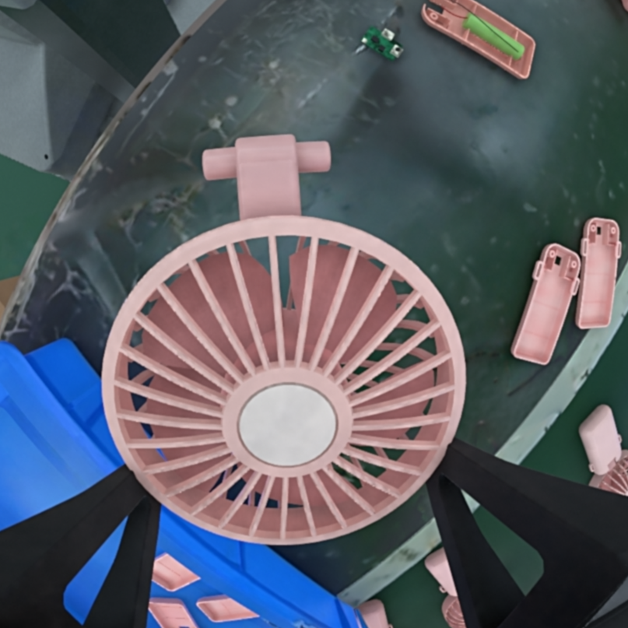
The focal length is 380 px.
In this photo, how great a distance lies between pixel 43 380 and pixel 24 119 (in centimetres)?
58.0

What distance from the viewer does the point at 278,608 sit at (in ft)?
0.681

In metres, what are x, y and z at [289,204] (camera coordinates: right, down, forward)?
(-0.005, -0.024, 0.081)

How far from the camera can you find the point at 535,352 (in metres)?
0.281

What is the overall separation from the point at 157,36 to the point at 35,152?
324mm

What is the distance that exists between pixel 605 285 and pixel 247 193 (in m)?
0.336

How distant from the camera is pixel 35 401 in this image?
156 mm

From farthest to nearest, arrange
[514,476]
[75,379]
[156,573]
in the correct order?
[156,573], [75,379], [514,476]

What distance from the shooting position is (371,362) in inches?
4.94

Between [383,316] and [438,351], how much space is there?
0.061 feet

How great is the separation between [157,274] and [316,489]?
74 mm

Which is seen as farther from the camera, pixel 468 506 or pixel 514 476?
pixel 468 506

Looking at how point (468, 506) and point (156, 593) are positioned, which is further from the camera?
point (156, 593)

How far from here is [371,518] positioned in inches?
3.79

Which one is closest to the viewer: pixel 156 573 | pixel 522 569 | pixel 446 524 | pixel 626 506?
pixel 626 506

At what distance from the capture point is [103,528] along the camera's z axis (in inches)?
2.58

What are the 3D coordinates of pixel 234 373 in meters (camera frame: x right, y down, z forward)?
(-0.016, 0.012, 0.077)

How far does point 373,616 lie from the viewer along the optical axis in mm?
336

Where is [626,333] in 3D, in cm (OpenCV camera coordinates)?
(32.6, 2.7, 31.0)

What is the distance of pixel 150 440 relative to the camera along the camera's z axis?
3.31 inches

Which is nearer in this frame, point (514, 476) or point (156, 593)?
point (514, 476)

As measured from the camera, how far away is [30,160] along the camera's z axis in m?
0.527

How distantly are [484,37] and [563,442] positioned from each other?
0.380 metres
